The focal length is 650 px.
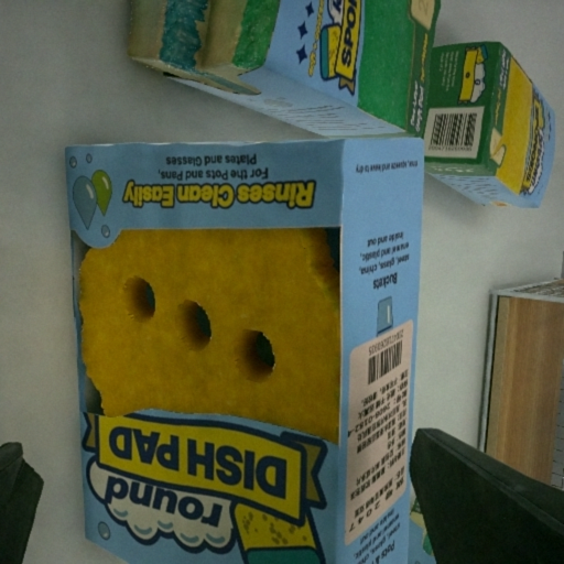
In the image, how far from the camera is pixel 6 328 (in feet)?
0.62

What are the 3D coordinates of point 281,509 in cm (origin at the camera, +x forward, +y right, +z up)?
(16.5, 0.0, -5.8)

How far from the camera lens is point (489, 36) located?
45.8cm

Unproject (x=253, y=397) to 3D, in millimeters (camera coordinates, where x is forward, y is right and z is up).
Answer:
(169, -7, -30)

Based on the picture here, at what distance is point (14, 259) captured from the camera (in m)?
0.19

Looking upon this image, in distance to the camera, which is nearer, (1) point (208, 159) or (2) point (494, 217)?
(1) point (208, 159)

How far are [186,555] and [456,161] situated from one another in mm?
259

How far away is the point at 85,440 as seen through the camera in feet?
0.70

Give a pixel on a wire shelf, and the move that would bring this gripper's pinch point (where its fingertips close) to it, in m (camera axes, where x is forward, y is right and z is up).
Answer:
[527,433], offset (0.451, 0.234, -0.107)

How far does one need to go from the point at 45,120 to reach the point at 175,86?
0.06 metres

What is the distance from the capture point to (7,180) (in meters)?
0.19

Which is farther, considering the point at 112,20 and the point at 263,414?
the point at 112,20

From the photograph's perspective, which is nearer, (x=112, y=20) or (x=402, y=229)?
(x=402, y=229)

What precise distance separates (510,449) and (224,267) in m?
0.46

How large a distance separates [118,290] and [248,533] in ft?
0.26

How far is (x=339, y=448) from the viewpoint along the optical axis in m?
0.15

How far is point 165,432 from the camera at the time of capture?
0.629ft

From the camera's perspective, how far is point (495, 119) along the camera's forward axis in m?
0.36
